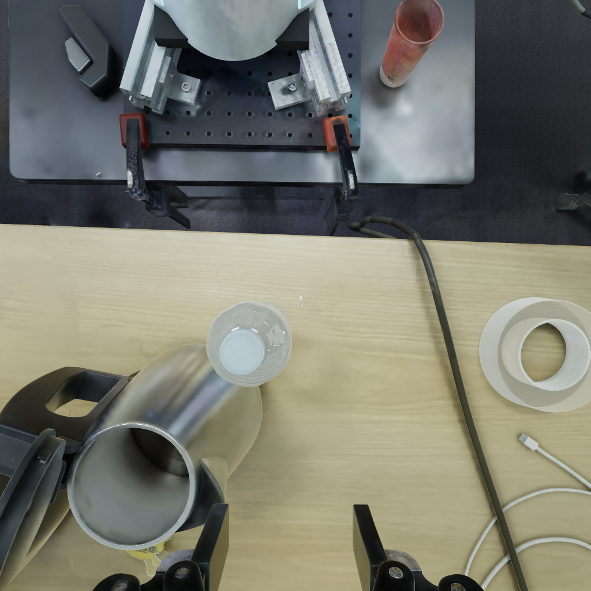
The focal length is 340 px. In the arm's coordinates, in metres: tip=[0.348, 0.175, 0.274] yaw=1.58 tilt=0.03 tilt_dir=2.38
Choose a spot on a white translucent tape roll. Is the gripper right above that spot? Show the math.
White translucent tape roll: pixel (569, 317)
Where the gripper would land: (288, 390)
Gap right in the picture ≈ 0.311 m
Gap up in the picture ≈ 0.084 m
Picture right, in the arm's axes = (cos(yaw), sin(yaw)) = (cos(1.58), sin(1.58)) = (-0.009, 1.000)
Picture up, in the arm's axes = (-sin(yaw), cos(yaw)) = (-1.000, -0.009)
Move = gap right · picture right + gap up · picture up = 0.311 · (-0.009, 1.000) + 0.084 · (-1.000, -0.009) = (-0.087, 0.310) m
Target = tip + move = (0.348, 0.175) + (-0.087, 0.310) = (0.261, 0.485) m
Length of the move = √((-0.087)² + 0.310²) = 0.322 m
Lined up (within 0.02 m)? 0.322 ≥ 0.02, so no
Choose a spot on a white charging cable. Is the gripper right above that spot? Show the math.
White charging cable: pixel (524, 437)
Where the gripper would land: (288, 390)
Gap right in the picture ≈ 0.274 m
Gap up in the picture ≈ -0.057 m
Picture right, in the arm's axes = (cos(yaw), sin(yaw)) = (cos(1.58), sin(1.58)) = (-0.009, 1.000)
Picture up, in the arm's axes = (-sin(yaw), cos(yaw)) = (-1.000, -0.009)
Move = gap right · picture right + gap up · picture up = 0.274 · (-0.009, 1.000) + (-0.057) · (-1.000, -0.009) = (0.055, 0.275) m
Target = tip + move = (0.348, 0.175) + (0.055, 0.275) = (0.403, 0.450) m
Length of the move = √(0.055² + 0.275²) = 0.280 m
Lined up (within 0.02 m)? 0.280 ≥ 0.02, so no
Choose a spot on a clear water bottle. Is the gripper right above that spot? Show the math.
Clear water bottle: pixel (273, 318)
Where the gripper would land: (288, 390)
Gap right in the picture ≈ -0.010 m
Gap up in the picture ≈ 0.091 m
Picture right, in the arm's axes = (cos(yaw), sin(yaw)) = (cos(1.58), sin(1.58)) = (-0.009, 1.000)
Picture up, in the arm's axes = (-sin(yaw), cos(yaw)) = (-1.000, -0.009)
Move = gap right · picture right + gap up · picture up = -0.010 · (-0.009, 1.000) + 0.091 · (-1.000, -0.009) = (-0.091, -0.011) m
Target = tip + move = (0.348, 0.175) + (-0.091, -0.011) = (0.257, 0.164) m
Length of the move = √((-0.091)² + (-0.011)²) = 0.092 m
Lined up (within 0.02 m)? 0.092 ≥ 0.02, so no
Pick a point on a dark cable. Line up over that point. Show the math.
Dark cable: pixel (423, 251)
Where the gripper would land: (288, 390)
Gap right in the picture ≈ 0.152 m
Gap up in the picture ≈ 0.160 m
Picture right, in the arm's axes = (cos(yaw), sin(yaw)) = (cos(1.58), sin(1.58)) = (-0.009, 1.000)
Picture up, in the arm's axes = (-sin(yaw), cos(yaw)) = (-1.000, -0.009)
Move = gap right · picture right + gap up · picture up = 0.152 · (-0.009, 1.000) + 0.160 · (-1.000, -0.009) = (-0.161, 0.151) m
Target = tip + move = (0.348, 0.175) + (-0.161, 0.151) = (0.187, 0.326) m
Length of the move = √((-0.161)² + 0.151²) = 0.221 m
Lined up already (within 0.02 m)? 0.221 ≥ 0.02, so no
